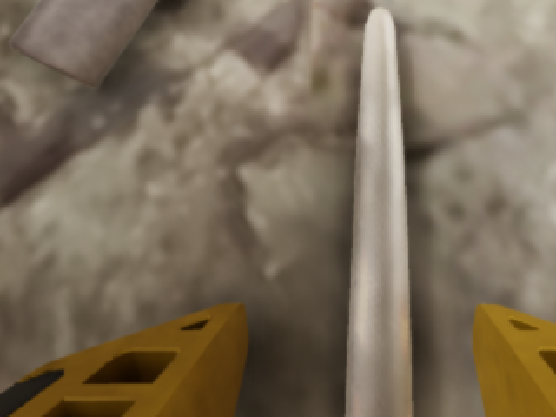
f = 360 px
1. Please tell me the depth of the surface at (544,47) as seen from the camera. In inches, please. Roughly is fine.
Around 4 inches
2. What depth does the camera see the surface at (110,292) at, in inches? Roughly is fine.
Around 5 inches
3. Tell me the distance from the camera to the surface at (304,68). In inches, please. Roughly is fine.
Around 4 inches
